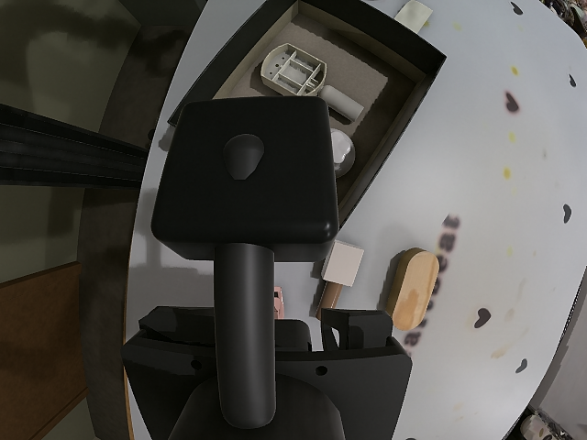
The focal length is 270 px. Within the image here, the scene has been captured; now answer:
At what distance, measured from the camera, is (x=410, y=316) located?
245 mm

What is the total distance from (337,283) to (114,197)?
1.155 m

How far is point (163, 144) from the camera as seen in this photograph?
10.29 inches

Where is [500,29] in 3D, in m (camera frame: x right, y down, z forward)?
(0.307, -0.283, 0.239)

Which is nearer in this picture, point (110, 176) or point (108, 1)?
point (110, 176)

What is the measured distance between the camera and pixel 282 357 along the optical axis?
75mm

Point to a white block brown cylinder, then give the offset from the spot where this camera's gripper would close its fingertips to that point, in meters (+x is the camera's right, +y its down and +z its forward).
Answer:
[348,260], offset (0.063, -0.029, 0.068)

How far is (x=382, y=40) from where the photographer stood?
218 mm

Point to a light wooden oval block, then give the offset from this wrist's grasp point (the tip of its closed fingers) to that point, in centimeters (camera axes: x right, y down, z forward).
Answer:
(414, 295), offset (13.3, 0.9, 6.6)

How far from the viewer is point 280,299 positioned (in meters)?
0.261

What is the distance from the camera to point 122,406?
1.103 m

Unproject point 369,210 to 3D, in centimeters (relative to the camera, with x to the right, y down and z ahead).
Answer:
(7.6, -1.0, 26.2)

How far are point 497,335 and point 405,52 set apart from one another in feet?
1.224

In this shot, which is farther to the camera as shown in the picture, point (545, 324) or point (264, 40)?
point (545, 324)

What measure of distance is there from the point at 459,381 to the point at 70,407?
187.6cm

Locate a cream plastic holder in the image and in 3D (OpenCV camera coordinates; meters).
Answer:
[298,76], at (0.005, -0.143, 0.240)

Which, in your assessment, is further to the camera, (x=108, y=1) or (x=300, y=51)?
(x=108, y=1)

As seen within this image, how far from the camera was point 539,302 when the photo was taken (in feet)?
0.872

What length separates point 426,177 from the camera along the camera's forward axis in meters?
0.258

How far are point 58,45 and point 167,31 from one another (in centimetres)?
54.3
